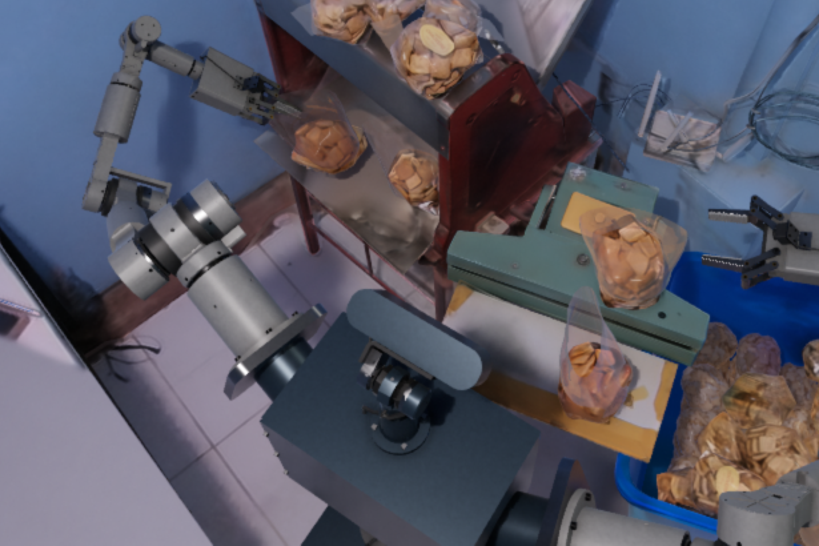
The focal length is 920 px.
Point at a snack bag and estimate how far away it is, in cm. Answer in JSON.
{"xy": [337, 151], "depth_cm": 179.4}
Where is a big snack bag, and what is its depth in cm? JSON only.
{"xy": [333, 16], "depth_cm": 154.5}
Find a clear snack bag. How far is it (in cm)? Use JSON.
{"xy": [642, 268], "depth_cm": 140.3}
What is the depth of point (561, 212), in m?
1.656
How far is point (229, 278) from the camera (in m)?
1.157
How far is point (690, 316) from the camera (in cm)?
150.8
